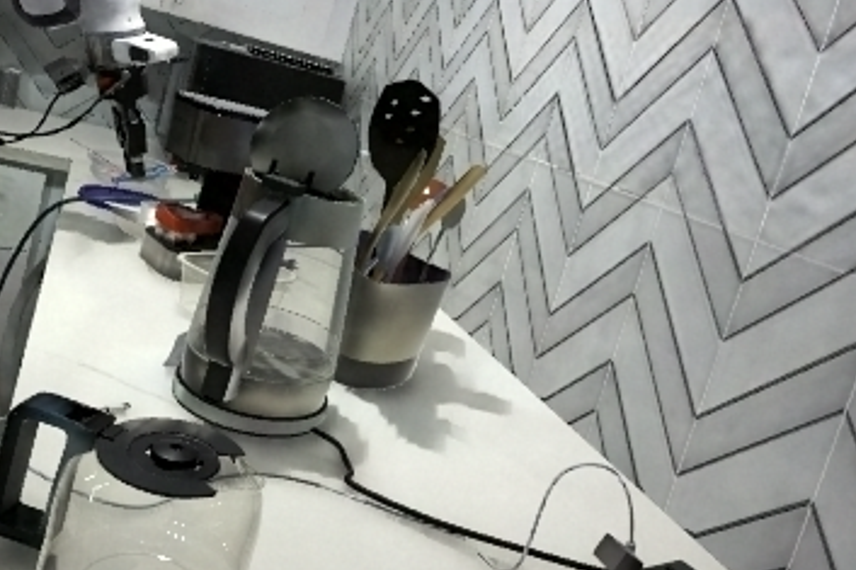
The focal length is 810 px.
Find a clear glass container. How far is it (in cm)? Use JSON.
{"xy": [238, 338], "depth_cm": 70.8}
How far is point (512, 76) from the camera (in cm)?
134.4
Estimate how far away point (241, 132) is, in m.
1.131
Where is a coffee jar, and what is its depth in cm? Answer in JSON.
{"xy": [103, 527], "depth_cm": 44.2}
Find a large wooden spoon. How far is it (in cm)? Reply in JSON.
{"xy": [401, 195], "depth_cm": 85.9}
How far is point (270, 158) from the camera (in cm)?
75.9
